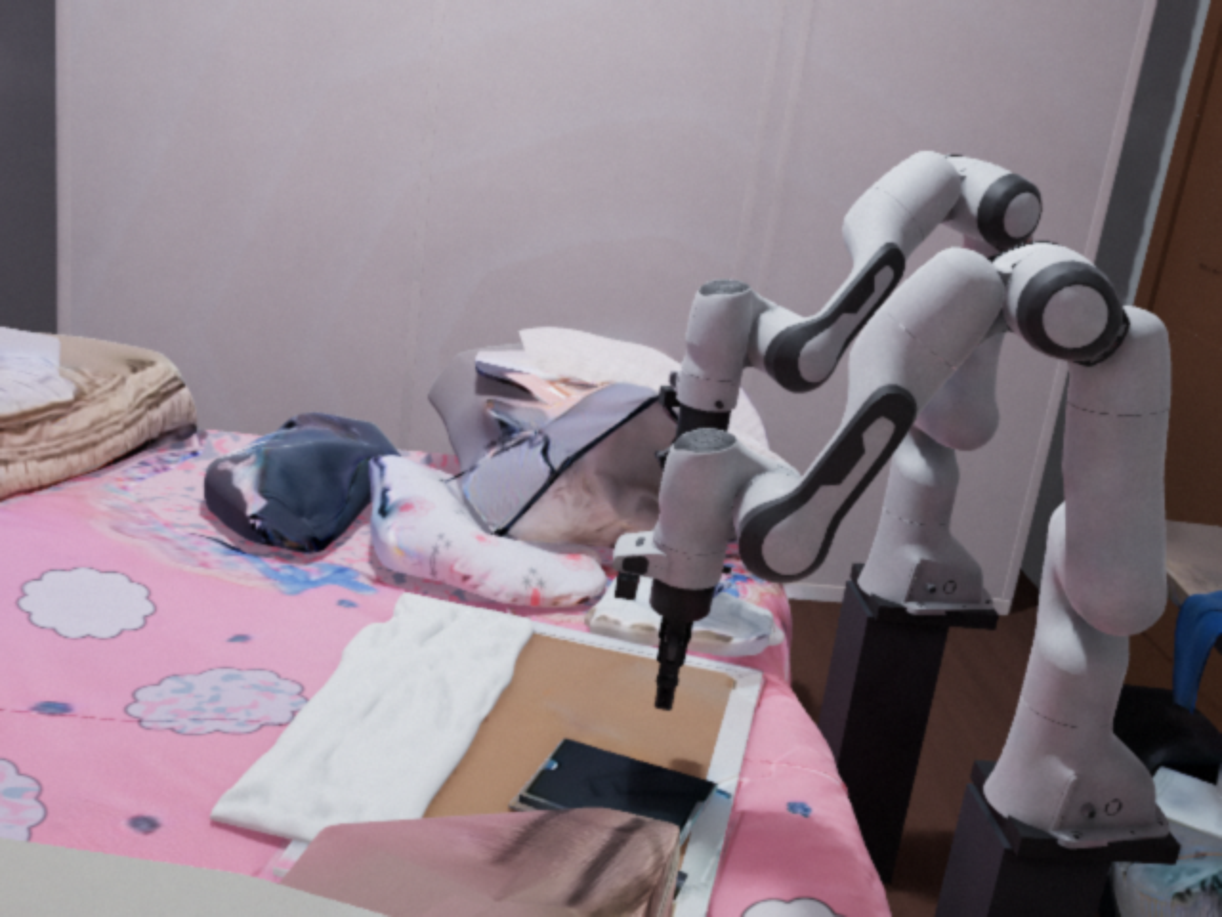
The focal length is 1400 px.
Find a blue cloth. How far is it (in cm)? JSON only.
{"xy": [1198, 608], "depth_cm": 189.6}
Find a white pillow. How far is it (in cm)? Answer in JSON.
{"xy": [449, 545], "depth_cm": 215.8}
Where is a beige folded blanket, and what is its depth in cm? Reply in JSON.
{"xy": [117, 398], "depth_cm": 241.0}
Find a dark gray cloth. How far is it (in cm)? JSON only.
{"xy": [283, 472], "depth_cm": 225.2}
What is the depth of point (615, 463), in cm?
224.1
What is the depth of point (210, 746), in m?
1.67
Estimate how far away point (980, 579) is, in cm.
229.8
